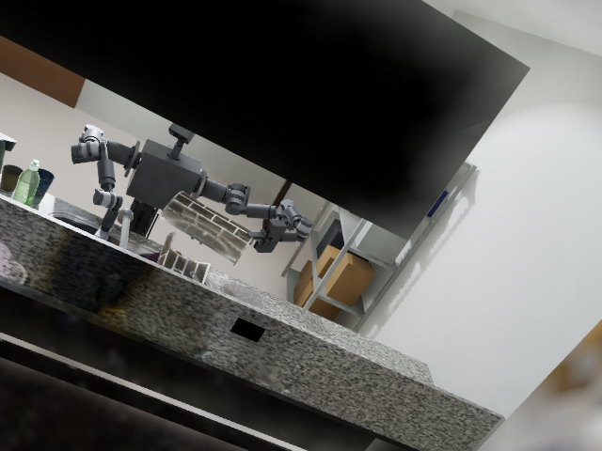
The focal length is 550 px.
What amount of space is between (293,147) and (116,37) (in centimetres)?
60.1

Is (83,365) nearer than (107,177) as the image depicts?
No

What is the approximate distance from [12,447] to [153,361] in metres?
0.711

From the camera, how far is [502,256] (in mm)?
2738

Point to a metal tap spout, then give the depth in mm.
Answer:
(127, 215), 2055 mm

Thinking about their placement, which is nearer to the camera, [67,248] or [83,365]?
[67,248]

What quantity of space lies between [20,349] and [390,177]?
2.072 m

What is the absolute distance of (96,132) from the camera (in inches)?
97.37

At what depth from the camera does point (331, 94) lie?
5.366 ft

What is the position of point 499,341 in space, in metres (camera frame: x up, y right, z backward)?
(-0.523, 0.892, -2.473)

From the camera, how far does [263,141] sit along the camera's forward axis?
5.567 feet

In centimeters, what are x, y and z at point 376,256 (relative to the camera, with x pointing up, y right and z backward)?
(-21.0, 50.5, -366.2)

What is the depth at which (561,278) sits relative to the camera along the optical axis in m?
2.289

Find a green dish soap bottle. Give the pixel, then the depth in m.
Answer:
(31,182), 2.096 m

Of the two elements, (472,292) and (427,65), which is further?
(472,292)

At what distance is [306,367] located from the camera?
6.943ft

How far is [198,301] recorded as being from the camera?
6.483ft

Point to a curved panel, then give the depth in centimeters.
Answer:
(209,234), 228.4 centimeters

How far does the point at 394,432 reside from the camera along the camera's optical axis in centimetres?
227.0

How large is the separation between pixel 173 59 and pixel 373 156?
2.186 ft
